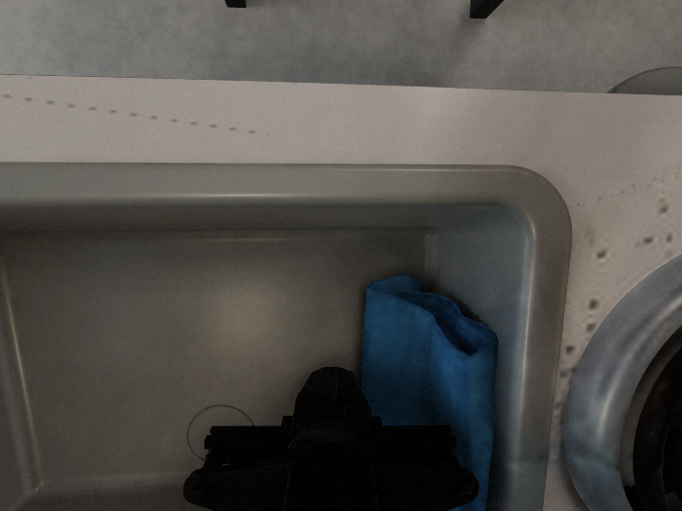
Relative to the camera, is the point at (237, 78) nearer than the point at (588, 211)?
no

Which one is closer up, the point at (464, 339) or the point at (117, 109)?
the point at (117, 109)

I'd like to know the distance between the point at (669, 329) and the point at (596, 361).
2.3 centimetres

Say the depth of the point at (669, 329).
11.1 centimetres

